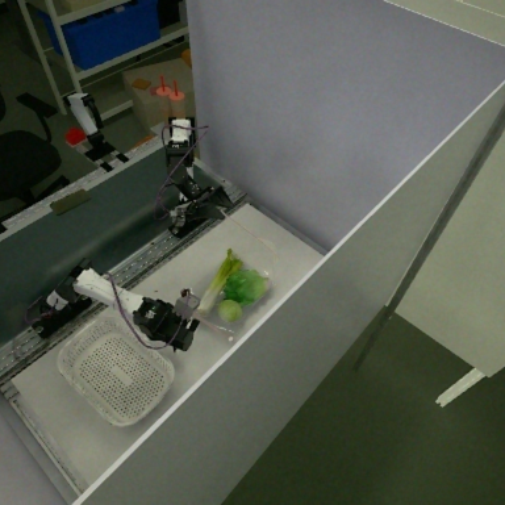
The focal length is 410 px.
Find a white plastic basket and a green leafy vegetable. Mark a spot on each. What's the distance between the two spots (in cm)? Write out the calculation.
White plastic basket: at (101, 339), depth ≈ 138.9 cm
Green leafy vegetable: at (245, 280), depth ≈ 144.8 cm
Difference in the image plane ≈ 52.7 cm
Depth difference = 144.8 - 138.9 = 5.9 cm
Distance = sqrt(difference in the image plane^2 + depth difference^2) = sqrt(52.7^2 + 5.9^2) = 53.0 cm
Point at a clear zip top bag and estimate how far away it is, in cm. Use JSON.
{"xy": [259, 257], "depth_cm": 151.4}
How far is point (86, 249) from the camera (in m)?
1.618
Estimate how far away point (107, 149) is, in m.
1.977
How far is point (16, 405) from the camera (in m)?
1.270
